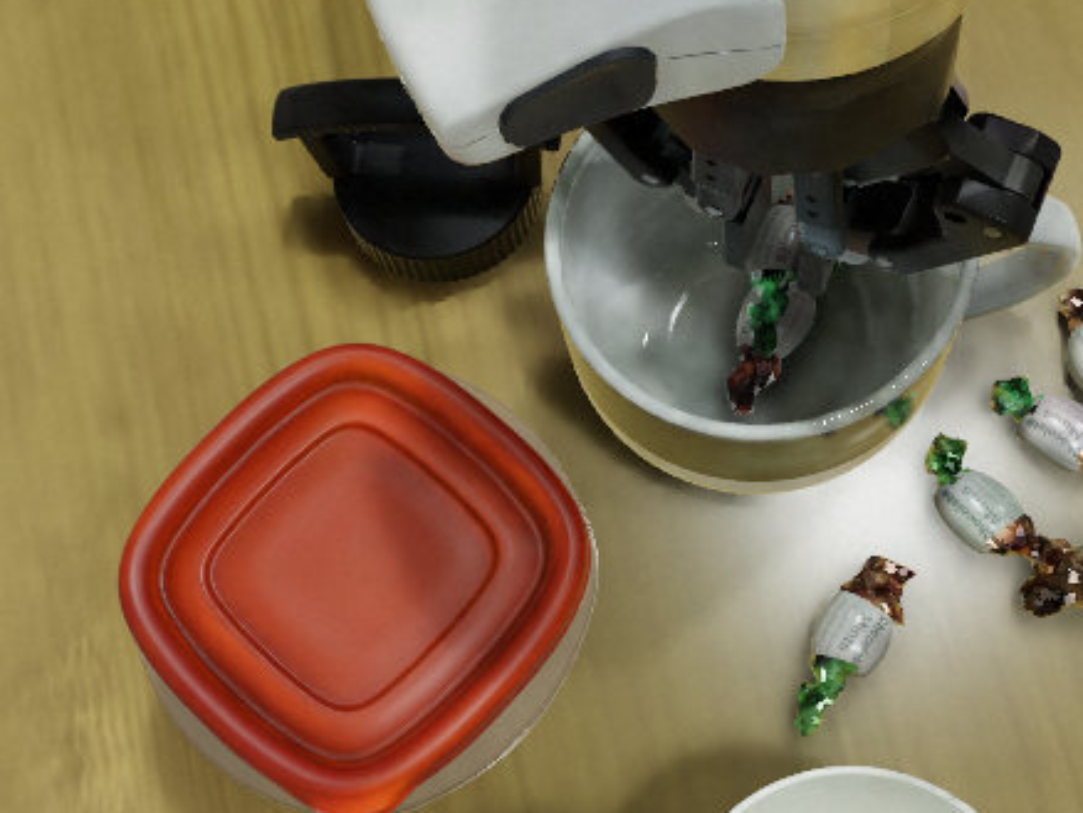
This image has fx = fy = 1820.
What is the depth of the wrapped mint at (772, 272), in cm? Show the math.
Actual size ≈ 4.8 cm
Opposite edges: (768, 357), (776, 197)
Size in pixels = √((776 - 768)² + (357 - 197)²) = 160 px
Distance from the camera = focal length · actual size / size in pixels = 1820 · 4.8 / 160 = 54.6 cm
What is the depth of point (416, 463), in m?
0.50
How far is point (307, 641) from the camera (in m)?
0.49
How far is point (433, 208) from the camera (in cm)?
59.4
